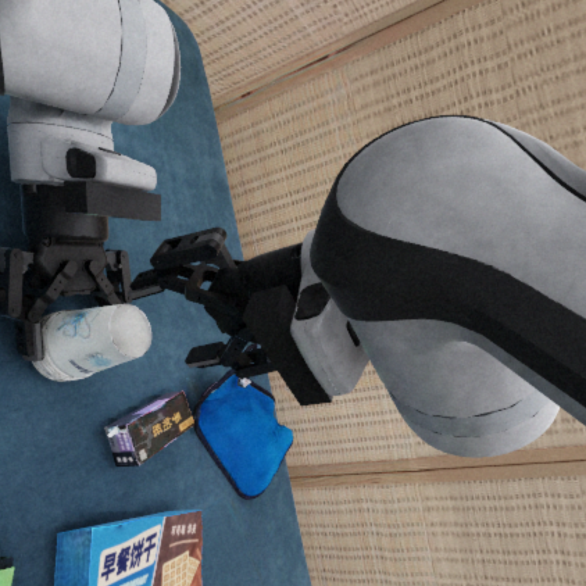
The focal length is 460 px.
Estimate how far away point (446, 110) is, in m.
0.963
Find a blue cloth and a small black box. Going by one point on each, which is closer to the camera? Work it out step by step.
Blue cloth: at (242, 449), depth: about 70.5 cm
Small black box: at (167, 415), depth: about 55.6 cm
Compare the depths: 55.6 < 70.5
Closer: small black box
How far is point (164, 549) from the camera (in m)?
0.496
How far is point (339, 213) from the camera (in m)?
0.175
